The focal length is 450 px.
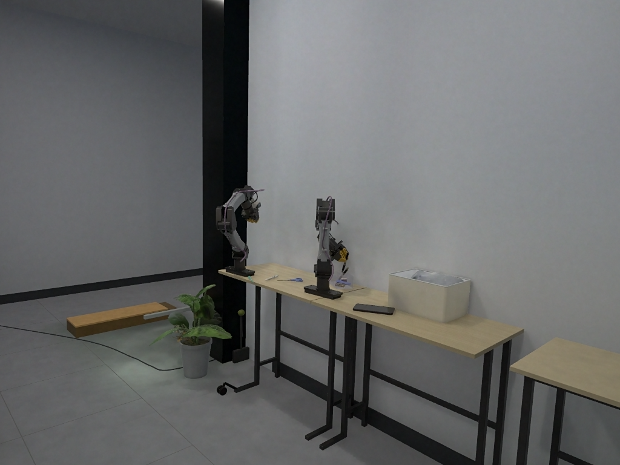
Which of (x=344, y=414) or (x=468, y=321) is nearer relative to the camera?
(x=468, y=321)

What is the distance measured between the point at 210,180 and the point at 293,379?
1433mm

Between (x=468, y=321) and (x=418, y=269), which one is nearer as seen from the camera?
(x=468, y=321)

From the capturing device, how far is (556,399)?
1658mm

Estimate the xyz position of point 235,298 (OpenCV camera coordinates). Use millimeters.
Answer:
(-521, 462, 3119)

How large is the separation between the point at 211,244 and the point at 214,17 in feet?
4.883

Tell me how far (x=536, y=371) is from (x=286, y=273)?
1.517 m

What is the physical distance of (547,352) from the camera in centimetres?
153.7

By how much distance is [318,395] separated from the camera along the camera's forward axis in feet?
8.800

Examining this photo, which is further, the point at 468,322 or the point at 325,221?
the point at 325,221

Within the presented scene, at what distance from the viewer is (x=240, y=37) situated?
2.913m

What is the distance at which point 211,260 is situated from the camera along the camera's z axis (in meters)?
3.128

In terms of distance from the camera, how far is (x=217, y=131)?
295.5cm

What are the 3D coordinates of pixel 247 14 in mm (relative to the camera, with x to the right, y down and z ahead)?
(-409, -1422, 2927)

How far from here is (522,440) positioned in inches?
56.27

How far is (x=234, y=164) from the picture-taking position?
2.988 meters

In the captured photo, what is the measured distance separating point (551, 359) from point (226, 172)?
2.161m
